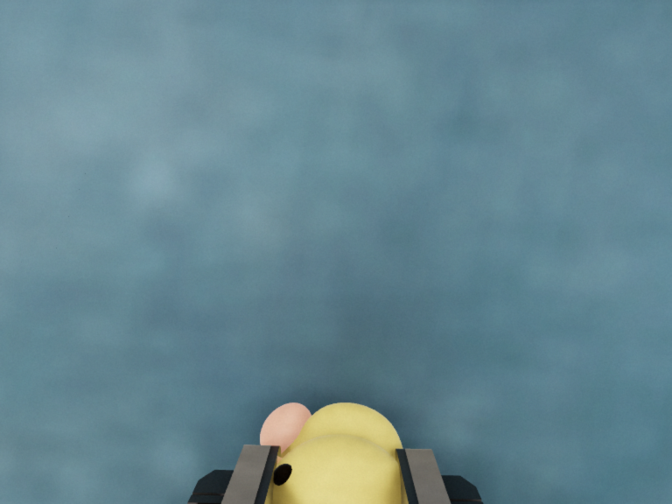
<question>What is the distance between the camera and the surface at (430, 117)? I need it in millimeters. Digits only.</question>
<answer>172</answer>
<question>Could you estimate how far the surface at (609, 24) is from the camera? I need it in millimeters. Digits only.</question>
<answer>170</answer>
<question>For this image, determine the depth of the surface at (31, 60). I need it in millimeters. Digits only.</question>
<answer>172</answer>
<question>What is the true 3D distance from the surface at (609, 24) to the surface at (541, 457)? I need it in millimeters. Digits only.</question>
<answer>95</answer>
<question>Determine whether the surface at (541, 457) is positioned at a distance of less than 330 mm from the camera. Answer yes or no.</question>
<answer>yes</answer>
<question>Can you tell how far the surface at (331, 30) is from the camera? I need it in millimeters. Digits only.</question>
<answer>171</answer>
